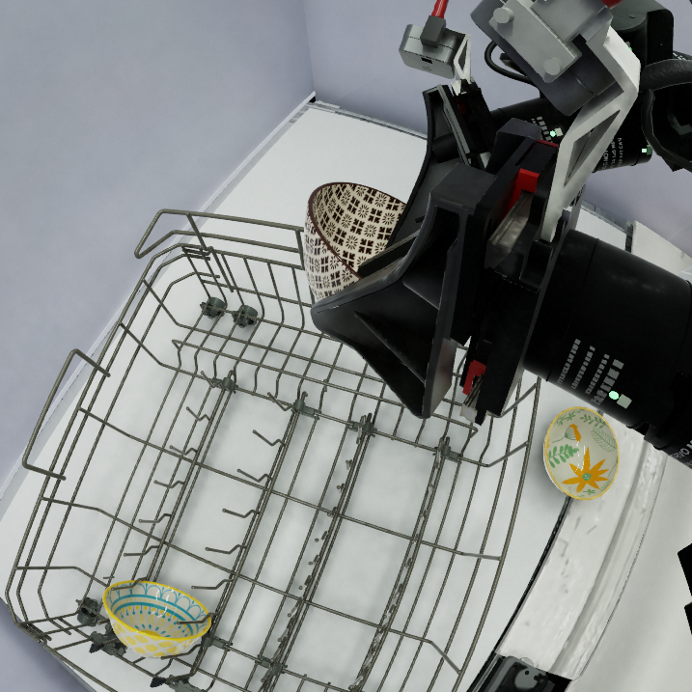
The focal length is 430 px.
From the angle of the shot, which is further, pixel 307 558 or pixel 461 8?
pixel 461 8

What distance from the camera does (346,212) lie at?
0.282 meters

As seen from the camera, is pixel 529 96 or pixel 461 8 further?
pixel 529 96

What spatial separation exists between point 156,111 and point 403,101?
520mm

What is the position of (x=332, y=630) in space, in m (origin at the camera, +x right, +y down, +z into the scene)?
(-0.003, 0.341, 0.447)

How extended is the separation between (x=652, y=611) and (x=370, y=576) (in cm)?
43.9

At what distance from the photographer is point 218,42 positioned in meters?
0.557

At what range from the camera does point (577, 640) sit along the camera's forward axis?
0.438 meters

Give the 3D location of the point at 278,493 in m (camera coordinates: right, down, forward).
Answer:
(-0.076, 0.172, 0.482)

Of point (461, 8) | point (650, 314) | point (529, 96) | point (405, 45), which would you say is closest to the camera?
point (650, 314)

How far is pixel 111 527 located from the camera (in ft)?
1.497

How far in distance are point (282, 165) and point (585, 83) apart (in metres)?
0.760

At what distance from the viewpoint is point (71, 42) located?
34.3 cm

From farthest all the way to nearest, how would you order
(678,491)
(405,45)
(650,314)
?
(678,491) > (405,45) > (650,314)

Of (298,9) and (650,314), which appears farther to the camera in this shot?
(298,9)

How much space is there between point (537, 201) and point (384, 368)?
0.108 m

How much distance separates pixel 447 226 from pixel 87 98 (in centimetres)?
50.9

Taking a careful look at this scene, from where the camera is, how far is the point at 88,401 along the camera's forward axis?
56.9cm

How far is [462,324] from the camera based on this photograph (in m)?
0.130

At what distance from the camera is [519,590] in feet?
1.541

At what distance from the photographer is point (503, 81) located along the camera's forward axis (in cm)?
67.3

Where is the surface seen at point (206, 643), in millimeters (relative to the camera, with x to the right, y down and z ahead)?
(-145, 334, 388)

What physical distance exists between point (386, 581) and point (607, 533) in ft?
1.068
